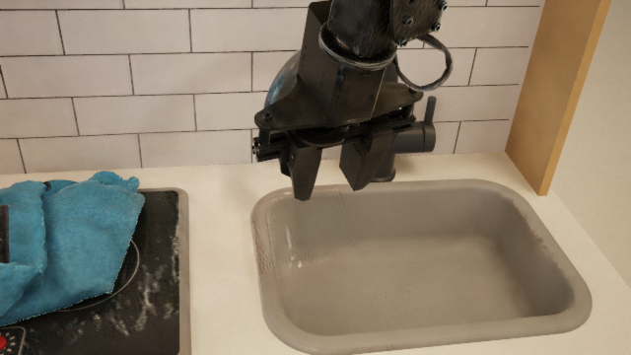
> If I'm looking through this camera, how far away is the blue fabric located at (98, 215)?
18.8in
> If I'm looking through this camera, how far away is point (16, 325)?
16.8in
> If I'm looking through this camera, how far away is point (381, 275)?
22.7in
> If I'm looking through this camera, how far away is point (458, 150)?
25.1in
